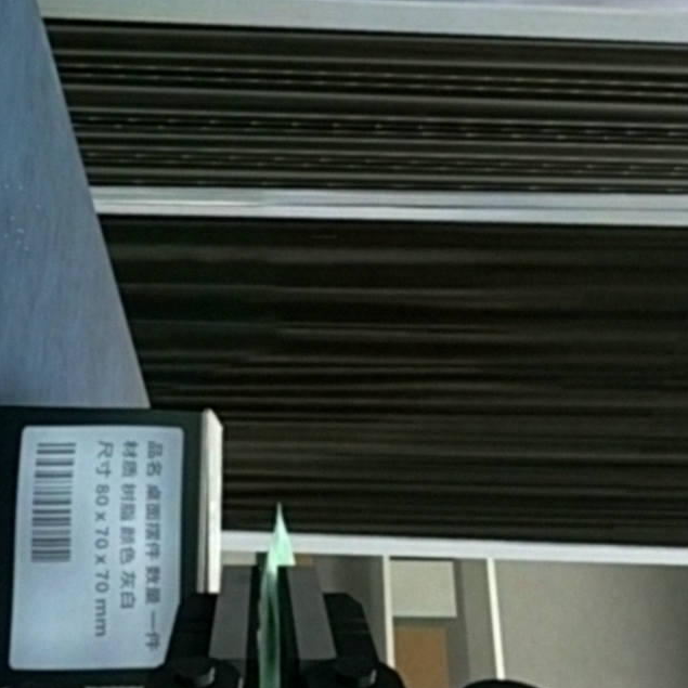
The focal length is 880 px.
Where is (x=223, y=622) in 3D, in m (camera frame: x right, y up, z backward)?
(-0.018, -0.041, -0.127)

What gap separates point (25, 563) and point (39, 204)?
0.559ft

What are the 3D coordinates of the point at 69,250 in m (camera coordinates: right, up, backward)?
(-0.146, 0.049, -0.454)

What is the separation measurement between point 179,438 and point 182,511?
0.03 m

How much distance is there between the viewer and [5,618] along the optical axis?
0.29 m

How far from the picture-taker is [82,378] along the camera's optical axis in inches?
19.40

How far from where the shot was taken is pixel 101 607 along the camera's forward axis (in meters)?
0.30

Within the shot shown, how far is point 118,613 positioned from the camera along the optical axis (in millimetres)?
298

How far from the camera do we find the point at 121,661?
0.970ft

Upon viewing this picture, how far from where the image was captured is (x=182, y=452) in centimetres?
30.9

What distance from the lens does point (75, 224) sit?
0.47 metres

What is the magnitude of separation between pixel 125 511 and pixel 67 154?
22.4cm

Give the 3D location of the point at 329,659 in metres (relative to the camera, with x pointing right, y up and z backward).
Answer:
(-0.002, -0.042, -0.115)

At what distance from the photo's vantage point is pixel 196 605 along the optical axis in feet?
0.46

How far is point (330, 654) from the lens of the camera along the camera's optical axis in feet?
0.39
